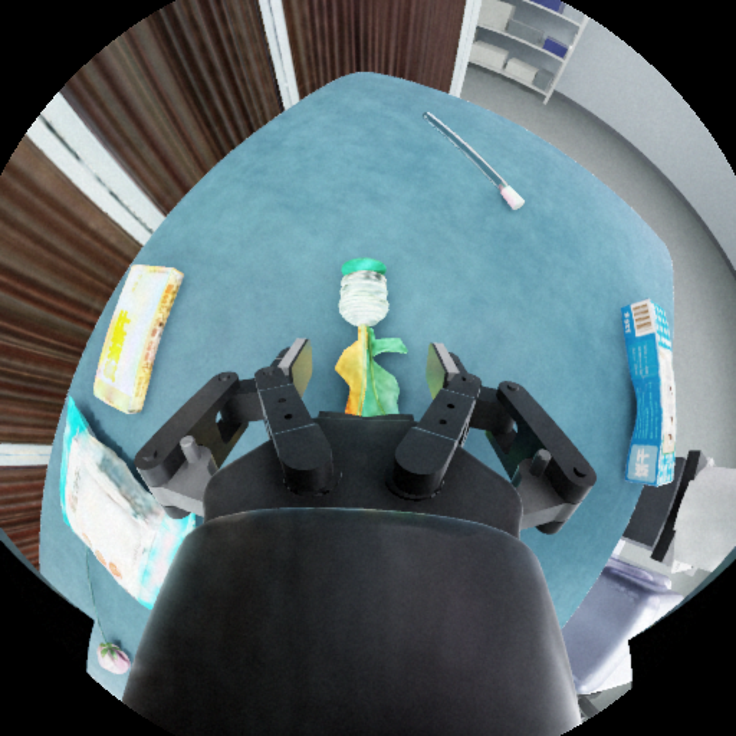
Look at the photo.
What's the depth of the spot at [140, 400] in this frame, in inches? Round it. 8 inches
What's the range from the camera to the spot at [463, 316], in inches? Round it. 9 inches
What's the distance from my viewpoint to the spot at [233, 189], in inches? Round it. 11 inches
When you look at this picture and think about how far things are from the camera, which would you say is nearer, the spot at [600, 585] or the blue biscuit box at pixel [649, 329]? The blue biscuit box at pixel [649, 329]
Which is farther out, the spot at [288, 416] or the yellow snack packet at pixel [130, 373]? The yellow snack packet at pixel [130, 373]
